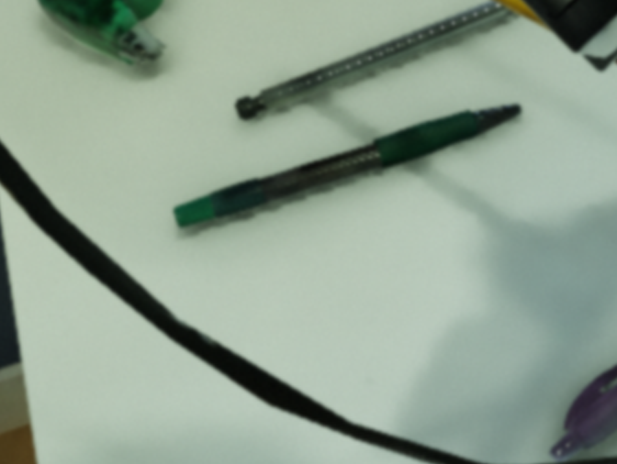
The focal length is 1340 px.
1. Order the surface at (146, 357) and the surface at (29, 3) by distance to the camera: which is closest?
surface at (146, 357)
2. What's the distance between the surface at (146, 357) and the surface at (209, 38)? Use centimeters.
16.1
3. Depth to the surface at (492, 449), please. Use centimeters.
40.8
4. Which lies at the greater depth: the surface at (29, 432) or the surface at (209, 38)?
surface at (29, 432)
